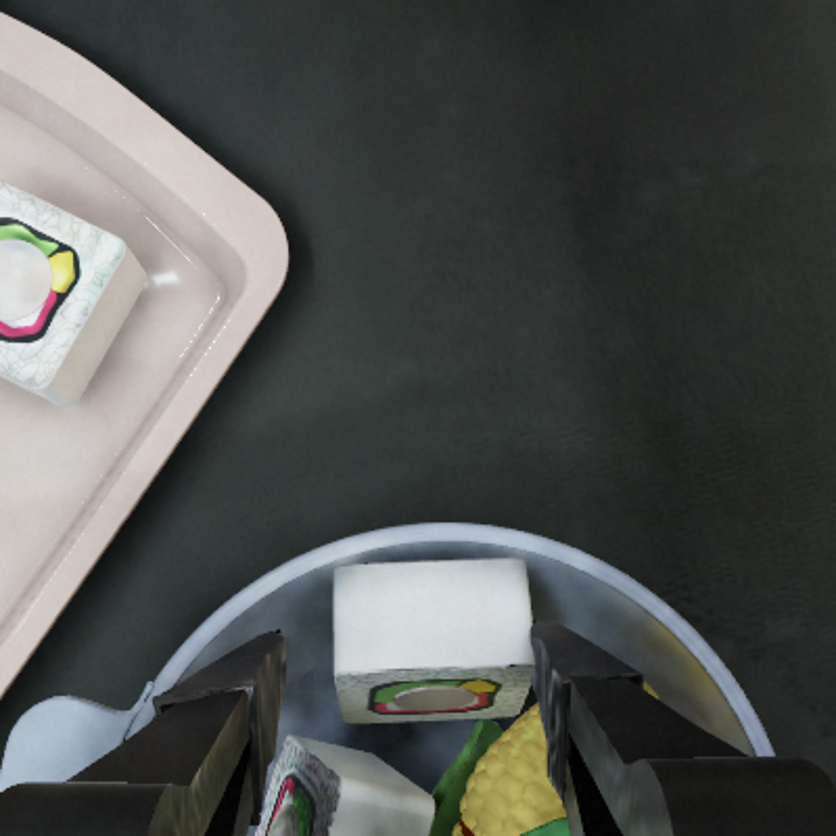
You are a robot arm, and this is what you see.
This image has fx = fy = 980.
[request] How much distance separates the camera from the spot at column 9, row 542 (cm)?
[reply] 22.2 cm
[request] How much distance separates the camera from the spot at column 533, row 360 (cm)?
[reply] 23.7 cm
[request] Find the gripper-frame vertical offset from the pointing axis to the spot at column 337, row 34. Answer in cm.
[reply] 12.5 cm up
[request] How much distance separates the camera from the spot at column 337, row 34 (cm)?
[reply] 25.0 cm
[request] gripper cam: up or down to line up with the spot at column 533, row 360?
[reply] up
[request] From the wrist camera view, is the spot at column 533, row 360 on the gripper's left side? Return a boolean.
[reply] false
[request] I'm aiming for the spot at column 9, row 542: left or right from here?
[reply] left
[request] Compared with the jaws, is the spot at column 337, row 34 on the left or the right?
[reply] left
